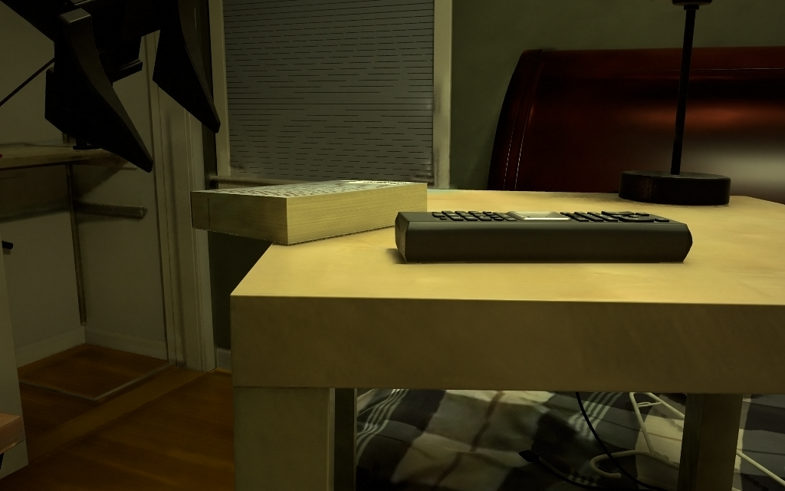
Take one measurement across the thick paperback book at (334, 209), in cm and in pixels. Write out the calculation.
Actual span ≈ 19.7 cm
Edges: (191, 221), (426, 203)
Span in pixels = √((426 - 191)² + (221 - 203)²) = 236 px
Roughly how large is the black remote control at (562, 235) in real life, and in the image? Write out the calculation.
Actual span ≈ 19.2 cm
Edges: (394, 236), (691, 235)
Span in pixels = √((691 - 394)² + (236 - 235)²) = 297 px
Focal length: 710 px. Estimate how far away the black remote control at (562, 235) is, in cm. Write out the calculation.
Depth = focal length · actual span / span in pixels = 710 · 19.2 / 297 = 45.9 cm
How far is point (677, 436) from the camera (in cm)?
116.9
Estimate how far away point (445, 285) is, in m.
0.386
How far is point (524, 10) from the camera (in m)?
2.285
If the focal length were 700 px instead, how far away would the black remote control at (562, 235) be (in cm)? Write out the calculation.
Depth = focal length · actual span / span in pixels = 700 · 19.2 / 297 = 45.3 cm
